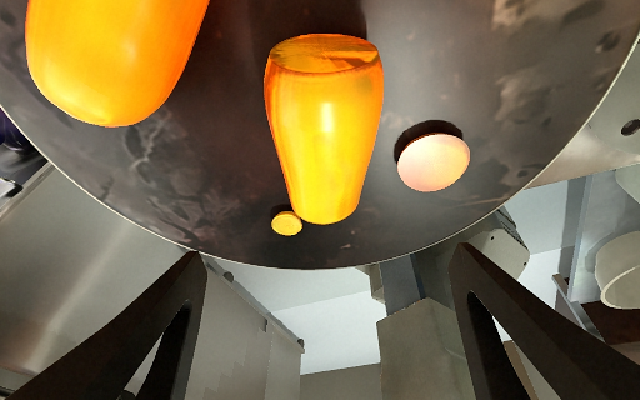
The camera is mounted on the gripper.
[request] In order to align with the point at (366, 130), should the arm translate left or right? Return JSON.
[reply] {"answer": "right"}
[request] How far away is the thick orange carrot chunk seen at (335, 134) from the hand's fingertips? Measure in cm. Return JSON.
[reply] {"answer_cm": 6}
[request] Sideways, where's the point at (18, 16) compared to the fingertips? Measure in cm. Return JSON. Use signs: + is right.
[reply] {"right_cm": -15}
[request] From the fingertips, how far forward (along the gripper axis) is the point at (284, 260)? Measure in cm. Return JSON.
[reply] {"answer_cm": 11}
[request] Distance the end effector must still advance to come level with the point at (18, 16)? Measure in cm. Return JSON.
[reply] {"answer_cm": 11}
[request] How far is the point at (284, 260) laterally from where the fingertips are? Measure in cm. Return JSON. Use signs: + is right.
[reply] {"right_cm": -4}
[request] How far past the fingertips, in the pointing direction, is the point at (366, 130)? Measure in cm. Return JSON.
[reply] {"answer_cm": 7}
